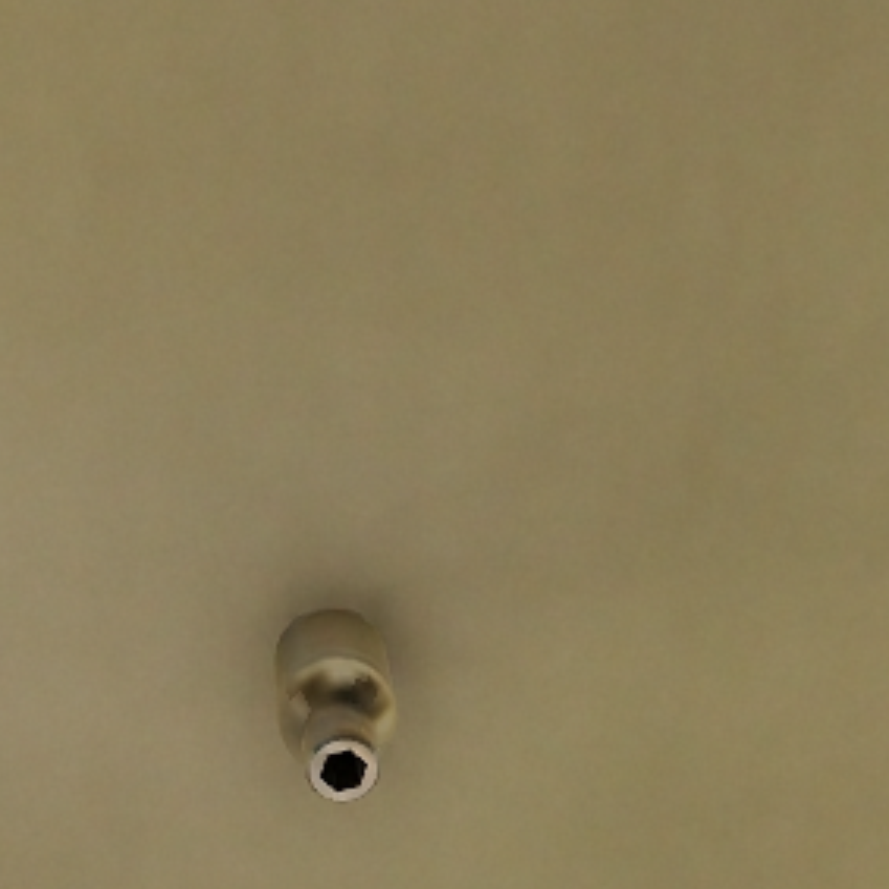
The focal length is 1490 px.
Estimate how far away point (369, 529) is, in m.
0.151
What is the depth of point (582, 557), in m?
0.154
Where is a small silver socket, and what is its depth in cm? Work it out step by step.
Location: (353, 689)
Opposite edges: (276, 707), (395, 699)
Span in pixels = sqrt((395 - 276)**2 + (707 - 699)**2) = 119 px
True span ~ 1.1 cm
Distance from the camera = focal length * true span / span in pixels = 1490 * 1.1 / 119 = 13.8 cm
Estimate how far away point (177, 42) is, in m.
0.133
